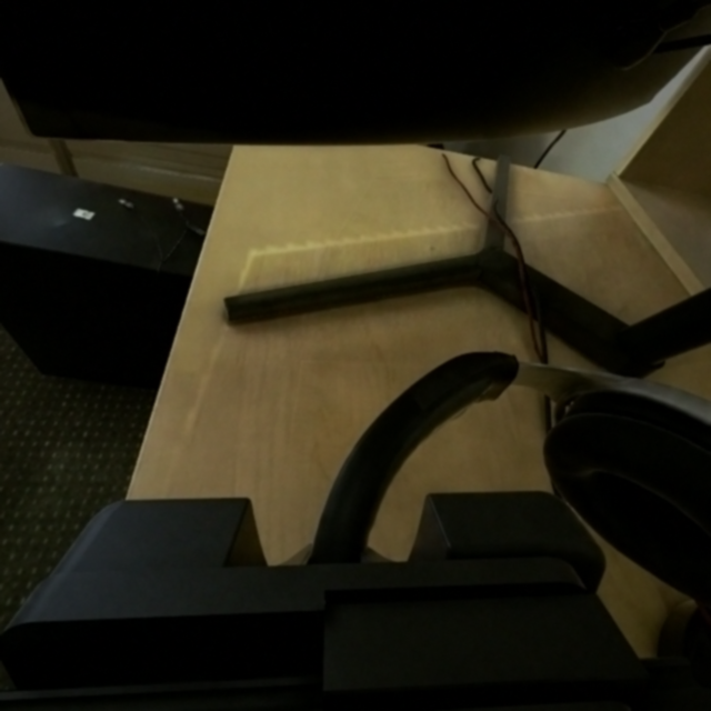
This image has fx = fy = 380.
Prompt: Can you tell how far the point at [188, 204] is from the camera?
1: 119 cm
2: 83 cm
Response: 2

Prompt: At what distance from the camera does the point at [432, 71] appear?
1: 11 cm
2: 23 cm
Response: 2

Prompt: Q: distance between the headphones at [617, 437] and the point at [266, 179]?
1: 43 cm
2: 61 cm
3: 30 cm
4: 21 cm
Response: 1

